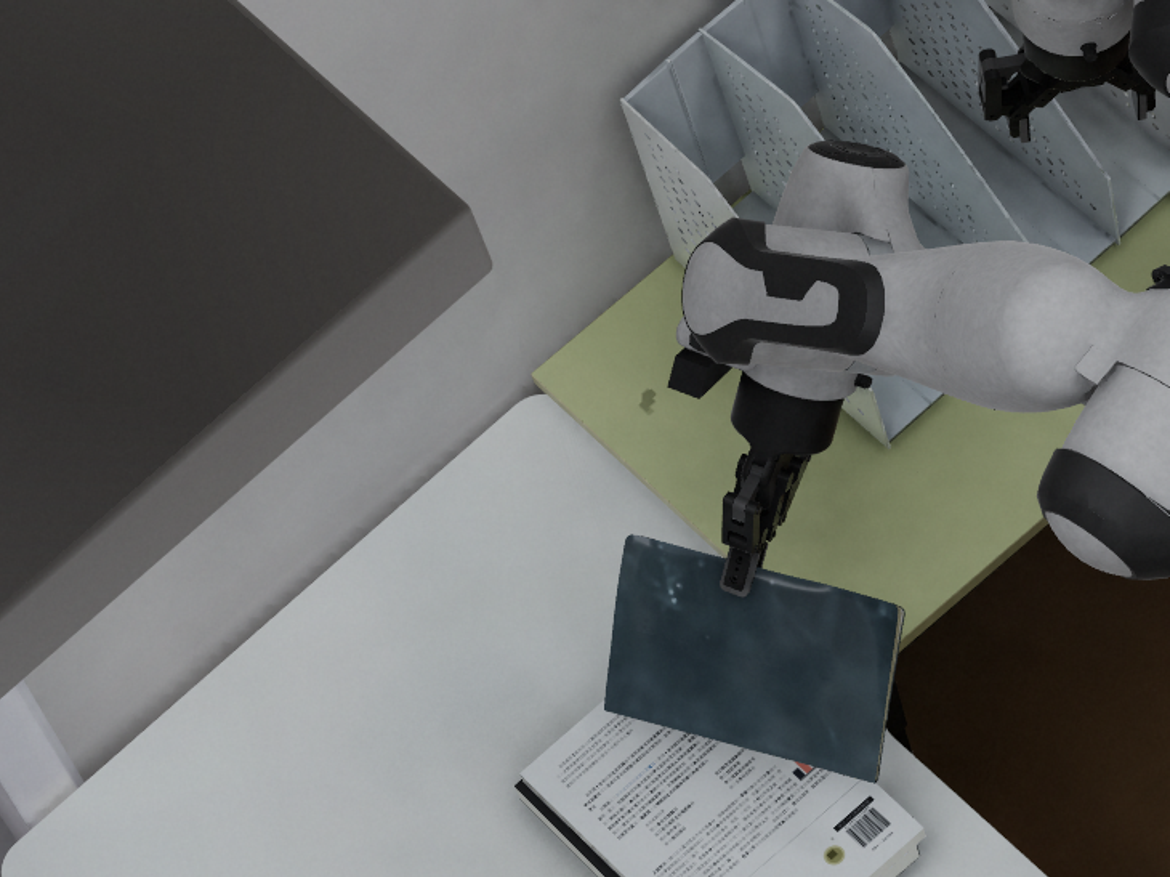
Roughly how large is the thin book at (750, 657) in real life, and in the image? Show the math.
True span ≈ 21.3 cm
Edge pixels: (614, 620), (891, 695)
Span in the image = √((891 − 614)² + (695 − 620)²) = 287 px
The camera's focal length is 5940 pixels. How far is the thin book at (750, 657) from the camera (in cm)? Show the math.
Distance = focal length × true span / span in the image = 5940 × 21.3 / 287 = 440.8 cm
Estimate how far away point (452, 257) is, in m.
2.322
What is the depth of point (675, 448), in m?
4.619
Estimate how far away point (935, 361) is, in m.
3.847
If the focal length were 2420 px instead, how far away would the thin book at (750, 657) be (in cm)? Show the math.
Distance = focal length × true span / span in the image = 2420 × 21.3 / 287 = 179.6 cm
